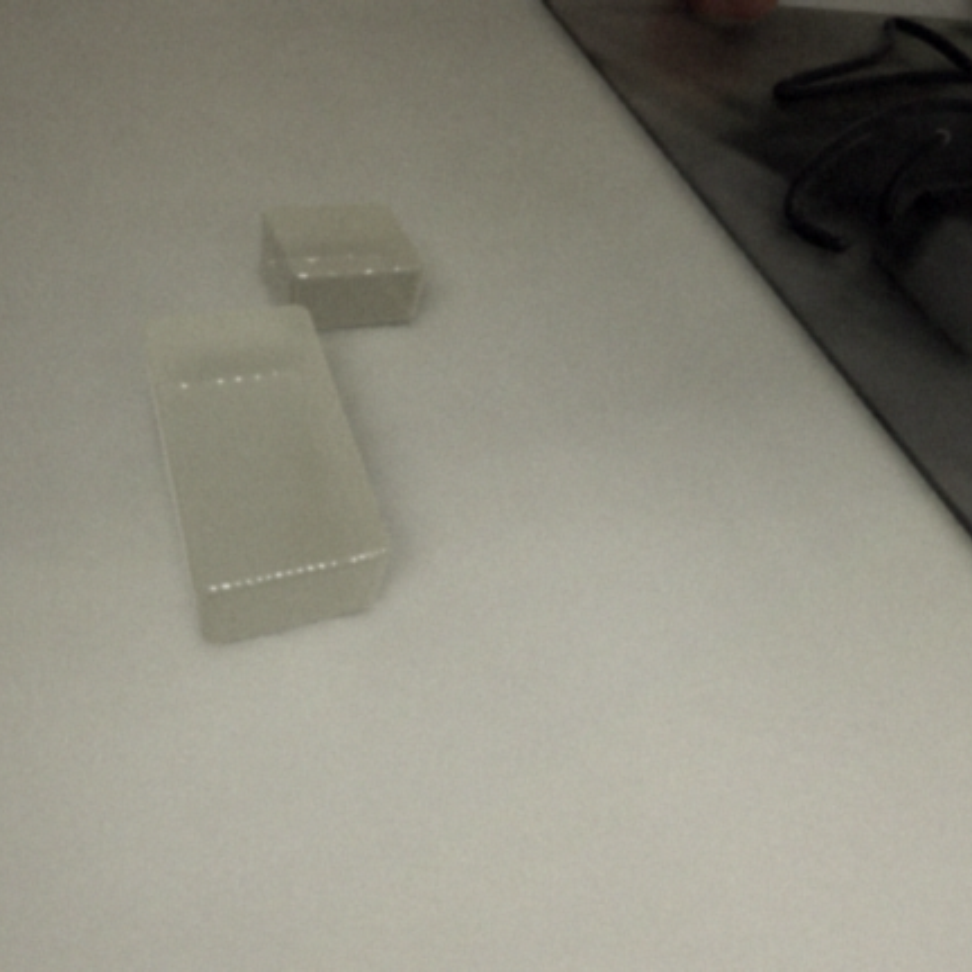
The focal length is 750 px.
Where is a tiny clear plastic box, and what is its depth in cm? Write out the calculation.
Location: (374, 266)
Edges: (261, 268), (425, 262)
Size in pixels = sqrt((425 - 261)^2 + (268 - 262)^2) = 164 px
True size ≈ 4.2 cm
Distance = focal length * true size / size in pixels = 750 * 4.2 / 164 = 19.2 cm
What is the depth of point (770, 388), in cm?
21.4
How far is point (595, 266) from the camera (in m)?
0.229
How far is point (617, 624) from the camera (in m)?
0.159
